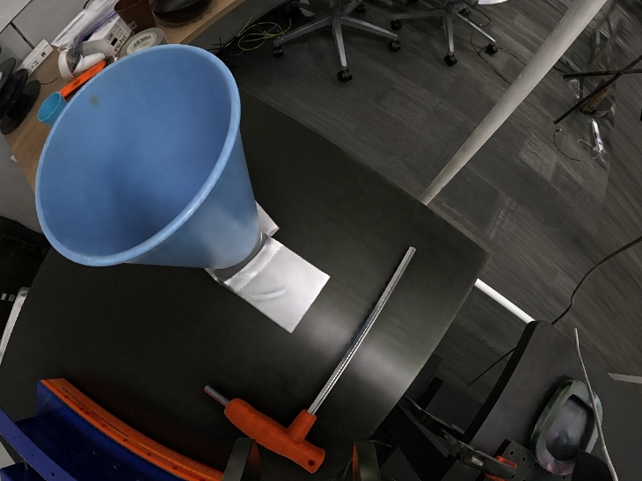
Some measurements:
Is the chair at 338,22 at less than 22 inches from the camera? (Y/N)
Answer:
N
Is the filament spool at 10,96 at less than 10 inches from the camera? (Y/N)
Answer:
N
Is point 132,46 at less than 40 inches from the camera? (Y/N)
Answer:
Y
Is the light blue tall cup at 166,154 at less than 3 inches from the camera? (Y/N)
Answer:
N
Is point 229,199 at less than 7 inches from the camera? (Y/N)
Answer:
Y
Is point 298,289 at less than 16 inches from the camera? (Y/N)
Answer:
Y
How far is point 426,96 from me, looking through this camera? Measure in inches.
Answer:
54.3 inches
